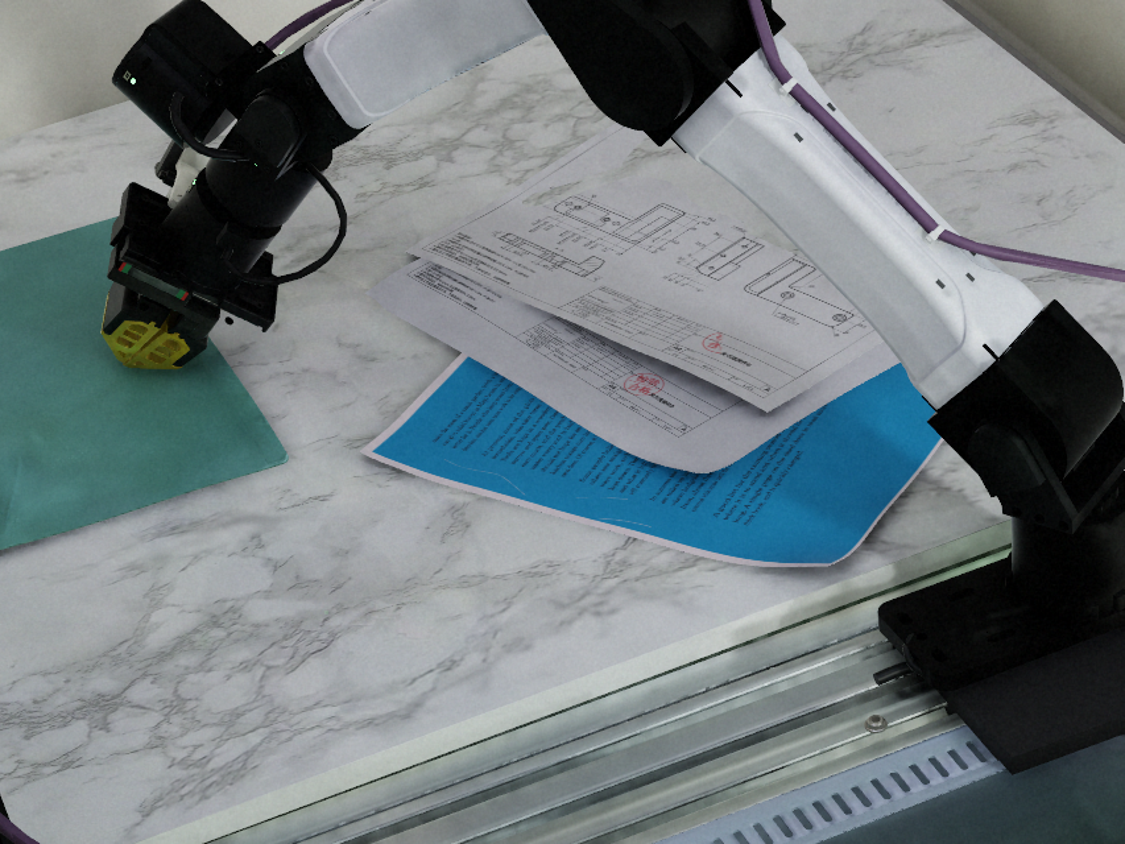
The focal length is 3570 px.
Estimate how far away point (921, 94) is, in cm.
230.6
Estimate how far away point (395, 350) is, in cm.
212.8
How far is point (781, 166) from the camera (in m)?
1.784
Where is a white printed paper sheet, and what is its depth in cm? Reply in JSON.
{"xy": [665, 267], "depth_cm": 216.9}
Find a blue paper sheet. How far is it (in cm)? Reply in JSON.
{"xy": [748, 513], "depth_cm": 195.9}
